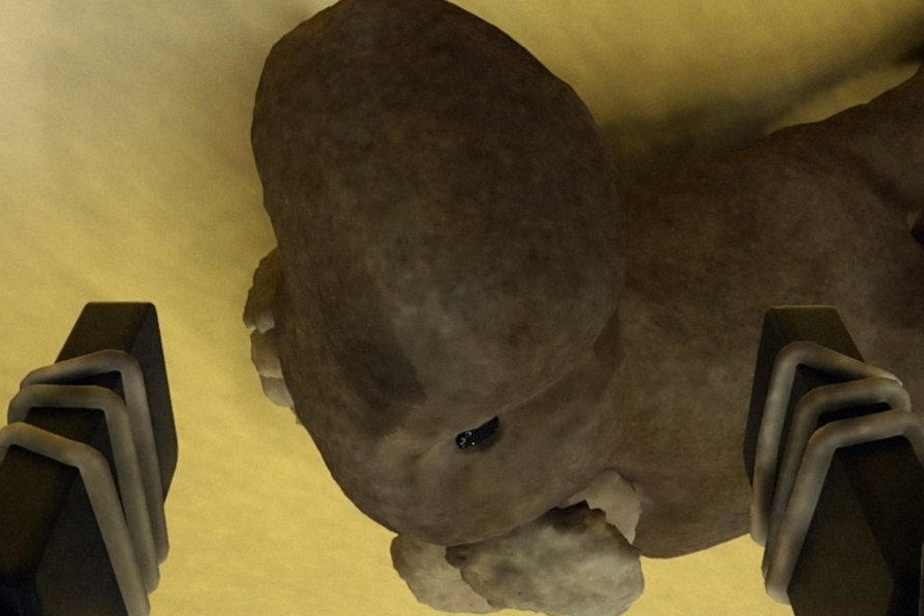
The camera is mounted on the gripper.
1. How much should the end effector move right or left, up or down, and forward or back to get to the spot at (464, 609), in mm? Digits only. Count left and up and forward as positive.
[-2, -83, 36]
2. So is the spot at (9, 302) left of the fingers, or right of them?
left
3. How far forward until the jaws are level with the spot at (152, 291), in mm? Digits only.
71
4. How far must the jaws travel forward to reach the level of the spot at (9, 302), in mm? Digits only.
62
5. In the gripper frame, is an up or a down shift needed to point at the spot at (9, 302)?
down
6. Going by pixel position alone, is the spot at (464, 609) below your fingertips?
Yes.
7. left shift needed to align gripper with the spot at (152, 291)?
Yes.
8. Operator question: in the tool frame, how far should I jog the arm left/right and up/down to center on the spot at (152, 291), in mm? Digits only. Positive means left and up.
[56, -38]
